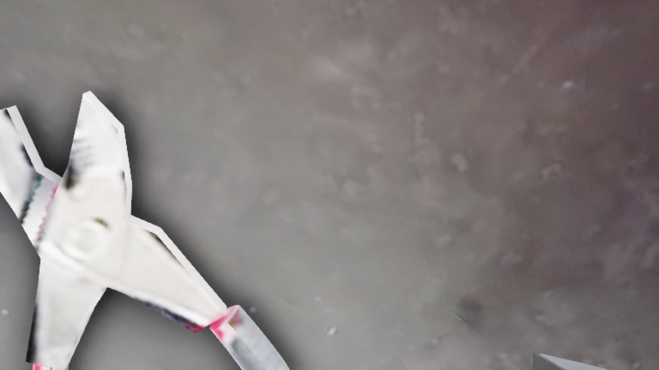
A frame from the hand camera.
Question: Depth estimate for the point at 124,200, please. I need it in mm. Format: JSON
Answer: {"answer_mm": 169}

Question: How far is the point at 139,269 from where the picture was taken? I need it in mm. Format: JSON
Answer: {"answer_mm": 176}

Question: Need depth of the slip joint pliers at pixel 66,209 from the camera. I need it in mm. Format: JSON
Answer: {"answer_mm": 168}

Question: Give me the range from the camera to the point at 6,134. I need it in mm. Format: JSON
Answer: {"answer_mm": 162}

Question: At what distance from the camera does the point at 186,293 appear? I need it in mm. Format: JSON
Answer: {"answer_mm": 180}

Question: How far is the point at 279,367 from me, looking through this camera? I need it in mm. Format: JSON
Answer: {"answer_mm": 188}

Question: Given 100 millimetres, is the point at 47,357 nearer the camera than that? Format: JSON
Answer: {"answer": false}

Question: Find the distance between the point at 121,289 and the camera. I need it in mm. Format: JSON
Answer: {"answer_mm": 177}

